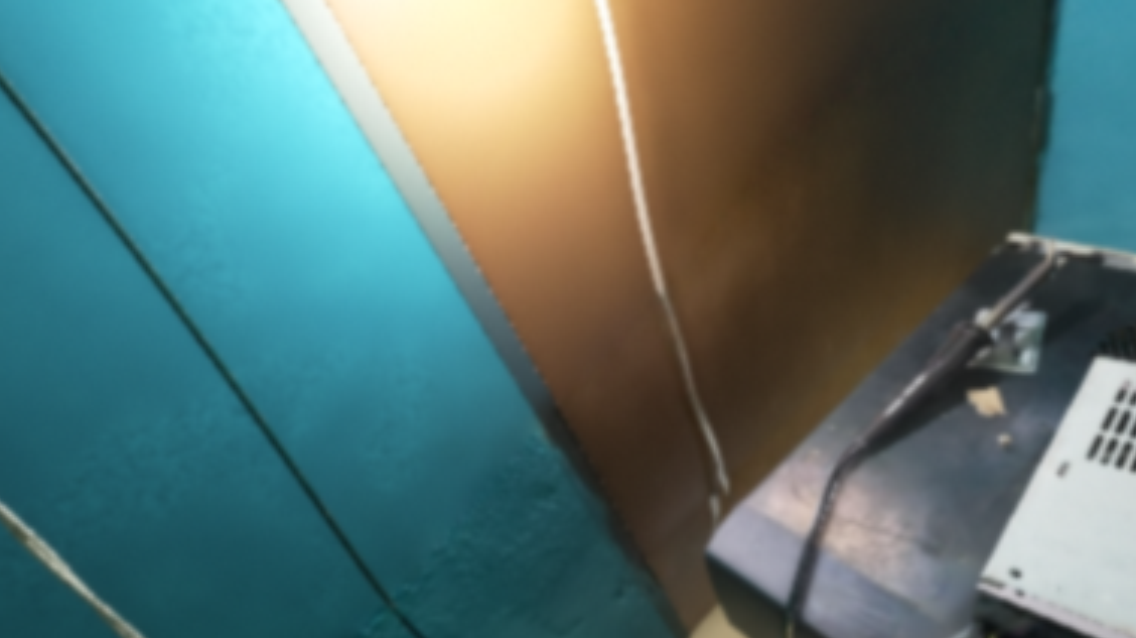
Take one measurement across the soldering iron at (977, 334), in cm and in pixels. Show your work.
Physical span: about 17.7 cm
Edges: (864, 448), (1051, 261)
Span in pixels = sqrt((1051 - 864)^2 + (448 - 261)^2) = 264 px
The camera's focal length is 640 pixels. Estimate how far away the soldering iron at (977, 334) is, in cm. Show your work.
Depth = focal length * physical span / span in pixels = 640 * 17.7 / 264 = 42.9 cm
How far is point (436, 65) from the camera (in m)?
0.387
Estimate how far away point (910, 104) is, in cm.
69.1
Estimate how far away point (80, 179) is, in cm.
27.9
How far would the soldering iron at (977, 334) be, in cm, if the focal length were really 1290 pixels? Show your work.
Depth = focal length * physical span / span in pixels = 1290 * 17.7 / 264 = 86.5 cm
